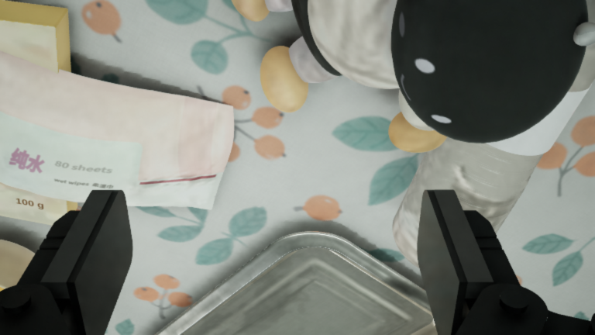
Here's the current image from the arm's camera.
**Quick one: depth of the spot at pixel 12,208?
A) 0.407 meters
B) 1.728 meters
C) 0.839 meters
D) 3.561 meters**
A) 0.407 meters

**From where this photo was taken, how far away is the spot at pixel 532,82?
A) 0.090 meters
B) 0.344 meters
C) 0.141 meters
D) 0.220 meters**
D) 0.220 meters

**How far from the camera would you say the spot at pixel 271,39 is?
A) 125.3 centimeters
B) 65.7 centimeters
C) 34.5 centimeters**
C) 34.5 centimeters

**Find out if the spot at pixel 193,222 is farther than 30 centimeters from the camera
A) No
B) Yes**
B) Yes

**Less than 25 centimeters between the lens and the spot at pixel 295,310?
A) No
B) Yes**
A) No

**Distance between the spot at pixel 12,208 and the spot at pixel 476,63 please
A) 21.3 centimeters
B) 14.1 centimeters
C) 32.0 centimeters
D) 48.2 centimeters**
C) 32.0 centimeters

